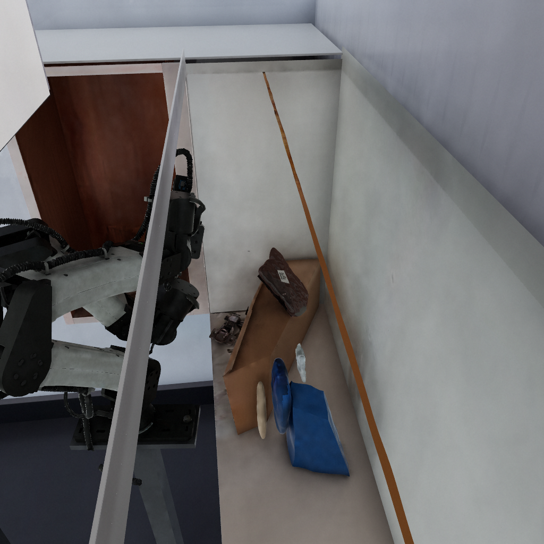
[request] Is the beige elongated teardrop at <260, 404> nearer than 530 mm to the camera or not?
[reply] no
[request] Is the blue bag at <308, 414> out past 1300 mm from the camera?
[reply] no
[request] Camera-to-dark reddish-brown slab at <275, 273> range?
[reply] approx. 963 mm
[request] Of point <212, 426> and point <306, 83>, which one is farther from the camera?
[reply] point <212, 426>
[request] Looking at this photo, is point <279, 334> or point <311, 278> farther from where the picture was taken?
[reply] point <311, 278>
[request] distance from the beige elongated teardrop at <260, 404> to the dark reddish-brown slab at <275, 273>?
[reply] approx. 257 mm
